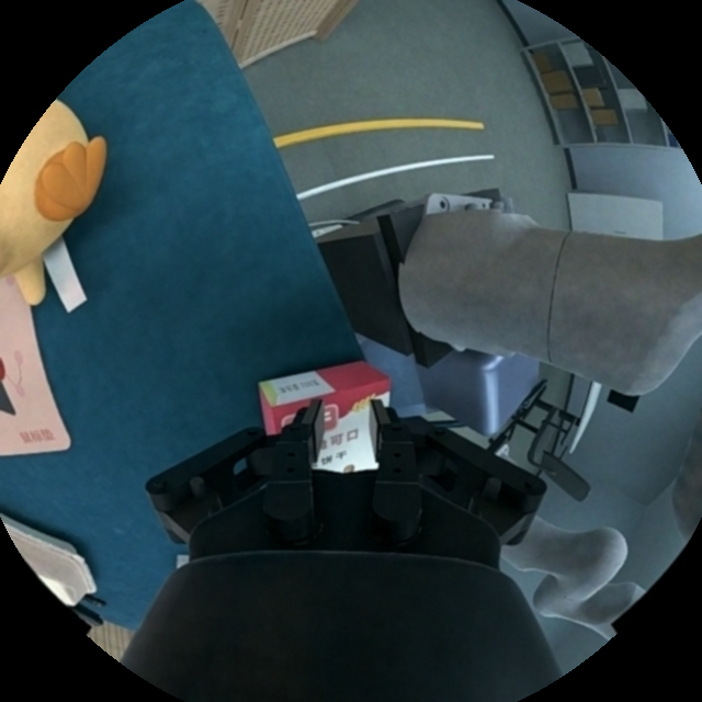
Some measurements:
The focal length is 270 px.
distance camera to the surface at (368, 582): 2cm.
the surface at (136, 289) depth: 15cm.
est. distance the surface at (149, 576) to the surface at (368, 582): 44cm.
